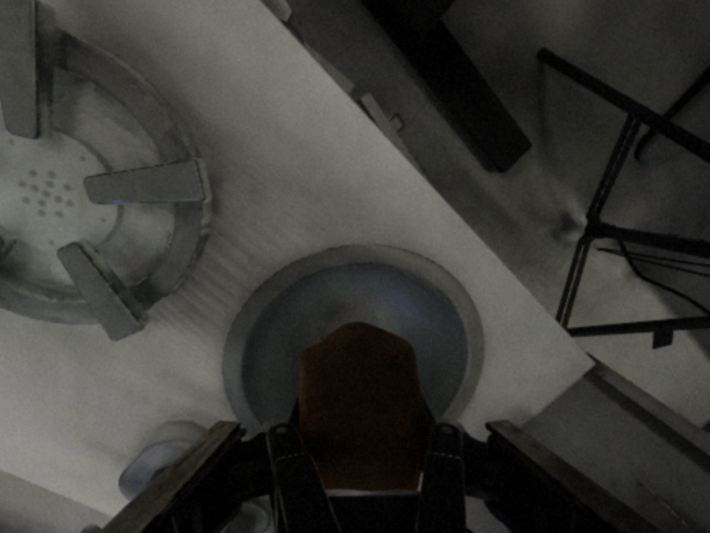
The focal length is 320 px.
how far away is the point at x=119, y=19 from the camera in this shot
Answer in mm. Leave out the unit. 138
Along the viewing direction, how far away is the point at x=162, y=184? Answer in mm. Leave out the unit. 134
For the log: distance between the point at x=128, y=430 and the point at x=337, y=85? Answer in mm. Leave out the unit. 233
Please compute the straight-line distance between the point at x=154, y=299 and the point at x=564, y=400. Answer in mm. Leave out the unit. 271
